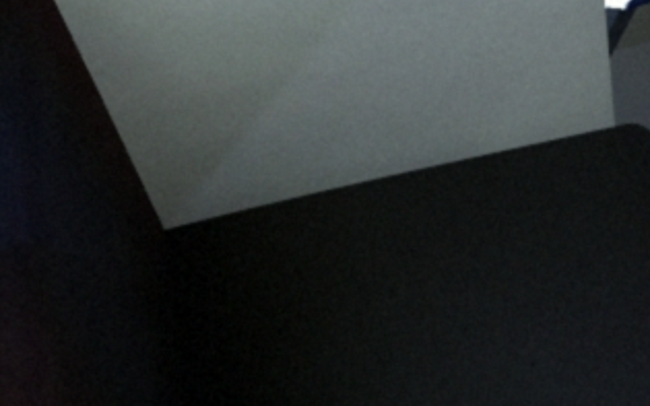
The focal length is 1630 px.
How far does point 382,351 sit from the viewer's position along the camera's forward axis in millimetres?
1298

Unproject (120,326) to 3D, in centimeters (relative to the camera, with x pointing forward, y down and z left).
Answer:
(109.8, 8.3, 13.6)

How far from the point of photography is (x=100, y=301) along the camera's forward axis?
1.059m

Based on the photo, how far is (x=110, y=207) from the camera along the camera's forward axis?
122.1cm

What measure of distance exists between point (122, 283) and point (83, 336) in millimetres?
183

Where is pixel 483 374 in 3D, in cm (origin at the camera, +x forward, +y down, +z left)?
(125.6, 13.2, -12.3)

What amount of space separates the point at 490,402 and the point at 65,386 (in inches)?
17.03

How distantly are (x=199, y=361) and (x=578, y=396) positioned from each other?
0.313 metres

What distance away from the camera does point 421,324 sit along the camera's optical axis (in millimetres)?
1317

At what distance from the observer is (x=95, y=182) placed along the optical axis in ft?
3.928

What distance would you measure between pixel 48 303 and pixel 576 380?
47.4cm

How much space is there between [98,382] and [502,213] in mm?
546

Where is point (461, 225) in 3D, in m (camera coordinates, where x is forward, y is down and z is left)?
(1.420, 0.020, -0.119)

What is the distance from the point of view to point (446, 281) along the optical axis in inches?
53.48

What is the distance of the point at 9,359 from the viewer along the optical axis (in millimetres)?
840

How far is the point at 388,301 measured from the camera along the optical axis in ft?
4.425

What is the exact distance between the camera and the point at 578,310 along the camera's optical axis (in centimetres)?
130.0
